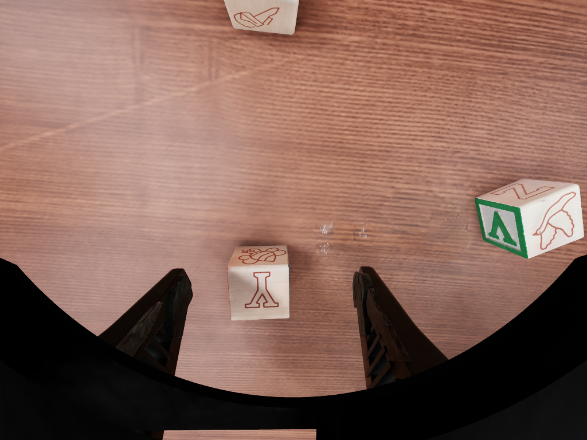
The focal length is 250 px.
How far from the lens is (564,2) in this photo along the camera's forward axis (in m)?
0.13

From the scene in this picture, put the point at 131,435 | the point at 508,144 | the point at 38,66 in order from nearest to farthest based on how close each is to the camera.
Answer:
the point at 131,435 < the point at 38,66 < the point at 508,144

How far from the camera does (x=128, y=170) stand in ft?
0.44

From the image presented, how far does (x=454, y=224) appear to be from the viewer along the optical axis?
0.505ft

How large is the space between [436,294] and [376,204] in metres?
0.08

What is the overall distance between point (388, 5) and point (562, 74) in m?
0.10

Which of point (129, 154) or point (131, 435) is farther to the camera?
point (129, 154)

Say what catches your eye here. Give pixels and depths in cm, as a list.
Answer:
- white cube (258, 287): 12.3 cm

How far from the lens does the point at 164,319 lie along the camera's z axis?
87mm

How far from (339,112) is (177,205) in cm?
10.1

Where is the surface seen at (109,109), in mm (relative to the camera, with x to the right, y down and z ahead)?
(-92, -56, 127)

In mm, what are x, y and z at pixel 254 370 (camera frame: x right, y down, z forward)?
(-27, 102, 172)

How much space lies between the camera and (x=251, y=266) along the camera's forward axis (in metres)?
0.12

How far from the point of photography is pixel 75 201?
137 mm

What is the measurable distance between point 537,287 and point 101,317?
0.28 m

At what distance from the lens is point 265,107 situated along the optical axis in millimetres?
131

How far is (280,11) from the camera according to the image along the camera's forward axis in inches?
4.09

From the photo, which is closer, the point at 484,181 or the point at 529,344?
the point at 529,344
